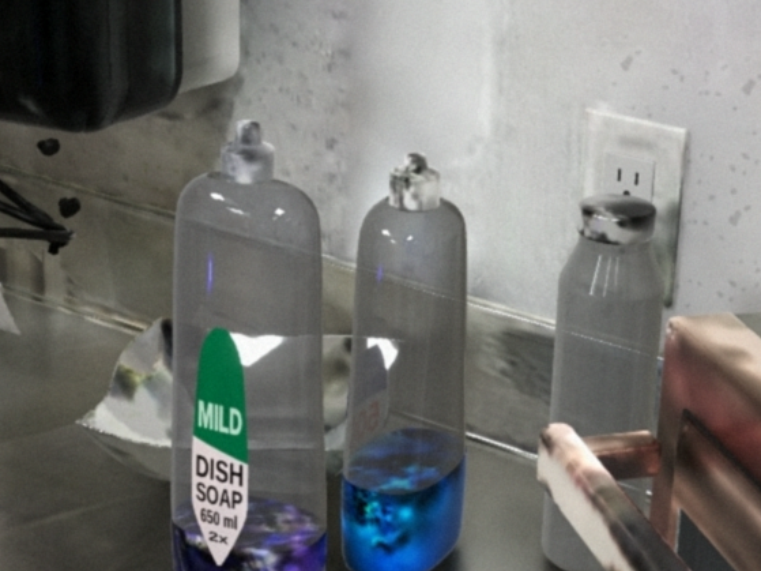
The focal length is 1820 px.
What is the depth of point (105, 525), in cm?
109.9
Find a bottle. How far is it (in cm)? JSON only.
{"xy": [596, 318], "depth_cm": 100.4}
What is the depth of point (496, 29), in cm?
113.6
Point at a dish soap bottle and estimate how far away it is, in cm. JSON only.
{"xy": [251, 277], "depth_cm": 93.3}
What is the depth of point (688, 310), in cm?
111.9
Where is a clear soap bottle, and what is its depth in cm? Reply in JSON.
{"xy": [394, 259], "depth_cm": 98.5}
